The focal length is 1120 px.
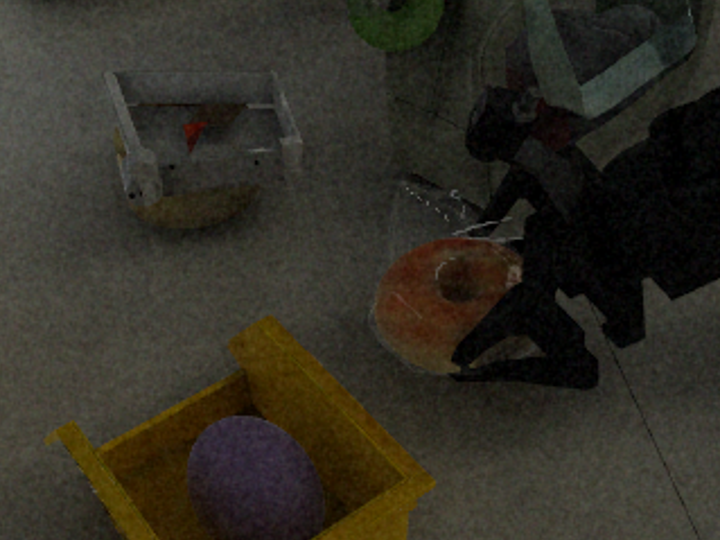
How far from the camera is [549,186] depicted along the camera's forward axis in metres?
0.546

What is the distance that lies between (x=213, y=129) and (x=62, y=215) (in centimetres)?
12.6

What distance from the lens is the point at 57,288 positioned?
726 mm

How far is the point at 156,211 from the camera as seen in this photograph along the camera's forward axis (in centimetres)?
75.5

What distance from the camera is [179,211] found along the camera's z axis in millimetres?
750

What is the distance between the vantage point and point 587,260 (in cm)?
55.0

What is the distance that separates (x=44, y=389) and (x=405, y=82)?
291mm

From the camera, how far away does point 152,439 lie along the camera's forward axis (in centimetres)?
60.8

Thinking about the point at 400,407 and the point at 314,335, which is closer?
the point at 400,407

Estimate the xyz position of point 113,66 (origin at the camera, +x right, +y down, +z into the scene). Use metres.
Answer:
(-0.202, -0.167, 0.921)

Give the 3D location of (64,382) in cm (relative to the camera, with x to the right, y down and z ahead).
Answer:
(-17.5, 6.7, 66.5)

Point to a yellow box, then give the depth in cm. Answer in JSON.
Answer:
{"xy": [344, 446], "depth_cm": 55.1}

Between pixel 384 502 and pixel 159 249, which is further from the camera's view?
pixel 159 249

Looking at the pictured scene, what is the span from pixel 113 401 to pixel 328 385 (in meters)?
0.165

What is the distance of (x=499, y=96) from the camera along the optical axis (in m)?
0.537

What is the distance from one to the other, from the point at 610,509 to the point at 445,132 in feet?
0.843

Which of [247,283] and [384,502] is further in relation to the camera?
[247,283]

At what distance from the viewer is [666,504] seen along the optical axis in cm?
57.8
